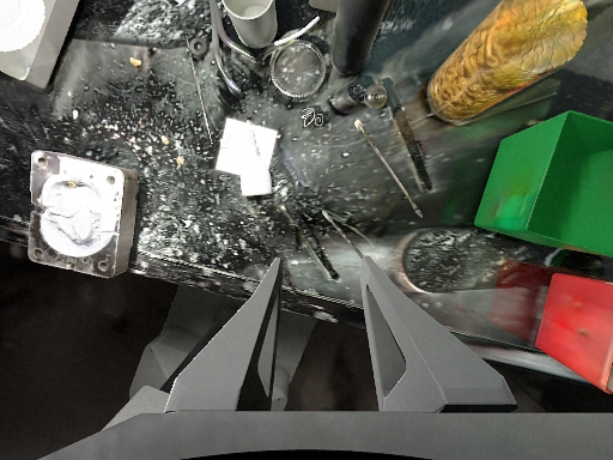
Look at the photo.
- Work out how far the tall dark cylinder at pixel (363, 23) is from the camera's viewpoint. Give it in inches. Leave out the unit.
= 9.5
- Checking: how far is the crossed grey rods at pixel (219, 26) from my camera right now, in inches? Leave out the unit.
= 12.5
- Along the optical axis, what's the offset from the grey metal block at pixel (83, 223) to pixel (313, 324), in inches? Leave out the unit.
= 22.9
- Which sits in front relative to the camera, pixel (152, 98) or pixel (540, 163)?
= pixel (540, 163)
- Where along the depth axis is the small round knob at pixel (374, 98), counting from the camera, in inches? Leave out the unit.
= 12.9
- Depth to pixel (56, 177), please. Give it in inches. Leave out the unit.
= 11.7
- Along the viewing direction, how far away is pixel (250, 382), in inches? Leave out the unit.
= 2.9
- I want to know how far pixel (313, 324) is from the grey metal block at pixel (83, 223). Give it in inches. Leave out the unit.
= 29.0
